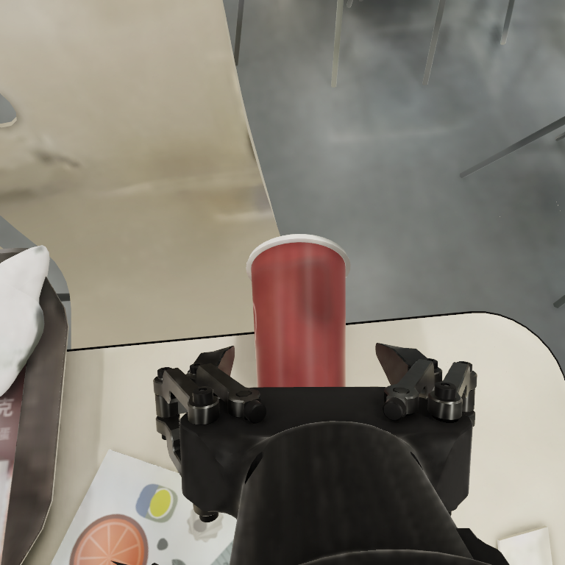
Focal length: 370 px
Query: Taking depth into account, what's the distance between the spot at pixel column 106, row 25 and the red paper cup at column 287, row 305? Measure in centimetres. Just the number.
Result: 33.8
Query: What depth does the camera see the red paper cup at column 287, row 305 at? Measure in centimetres. Just the number.
Result: 26.5
Query: Is the spot at pixel column 86, row 299 farther from the camera than the spot at pixel column 327, row 279?
Result: yes
Query: Distance from camera to the dark serving tray at column 34, row 421: does it exceed 60 cm?
Result: no
Query: Report the point-to-point distance between the dark serving tray at column 34, row 421 and the spot at pixel column 151, row 215. Measure in centimetres. Just the number.
Result: 40.7
Query: Which of the spot at pixel column 55, row 334 and the spot at pixel column 18, row 63 is at the front, depth-wise?
Result: spot at pixel column 55, row 334
Query: How far is the spot at pixel column 106, row 25 from me, looking through this camera? Measure in centimetres. Just the number.
Result: 36.3
